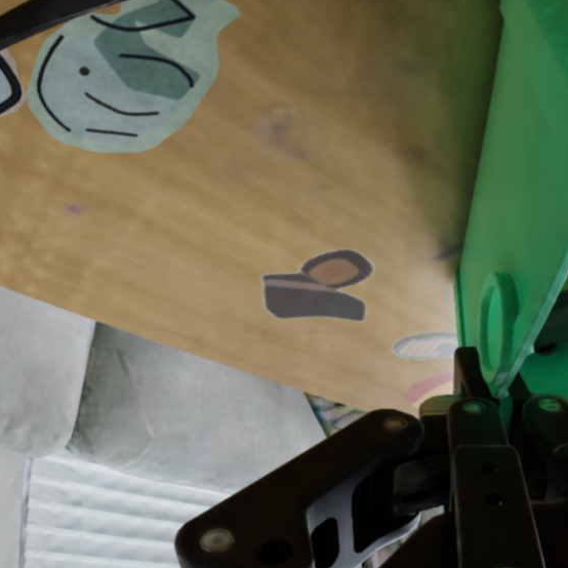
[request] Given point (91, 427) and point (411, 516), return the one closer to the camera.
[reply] point (411, 516)
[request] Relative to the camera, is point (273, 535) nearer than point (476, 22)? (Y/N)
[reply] Y
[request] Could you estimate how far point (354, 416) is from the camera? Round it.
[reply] 127 cm
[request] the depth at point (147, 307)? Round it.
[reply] 21 cm
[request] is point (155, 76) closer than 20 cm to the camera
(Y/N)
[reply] Y
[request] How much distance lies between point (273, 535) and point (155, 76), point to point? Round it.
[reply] 10 cm
